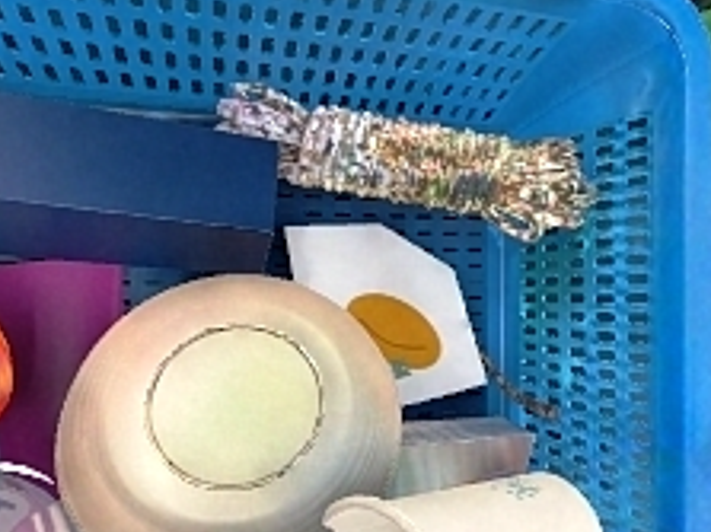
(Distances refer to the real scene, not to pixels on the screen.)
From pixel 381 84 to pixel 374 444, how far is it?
0.465 ft

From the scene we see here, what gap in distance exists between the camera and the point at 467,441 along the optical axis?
0.281 metres

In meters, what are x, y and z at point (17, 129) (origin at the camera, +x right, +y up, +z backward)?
(-0.097, 0.041, -0.240)

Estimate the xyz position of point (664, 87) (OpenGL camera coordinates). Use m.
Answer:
(0.113, 0.066, -0.235)

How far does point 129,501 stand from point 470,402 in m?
0.154

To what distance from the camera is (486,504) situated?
0.220 m

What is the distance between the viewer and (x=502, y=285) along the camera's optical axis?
323 millimetres

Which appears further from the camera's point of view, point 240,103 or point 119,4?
point 240,103

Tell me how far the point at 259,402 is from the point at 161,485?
0.112 ft

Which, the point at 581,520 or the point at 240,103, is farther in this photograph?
the point at 240,103

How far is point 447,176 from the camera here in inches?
10.27

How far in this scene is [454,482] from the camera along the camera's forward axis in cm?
27.8

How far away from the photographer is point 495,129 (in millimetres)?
321

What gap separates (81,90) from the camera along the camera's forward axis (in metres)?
0.291

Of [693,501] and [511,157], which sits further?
[511,157]

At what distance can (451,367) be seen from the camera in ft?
0.979

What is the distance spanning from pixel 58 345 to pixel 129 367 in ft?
0.204
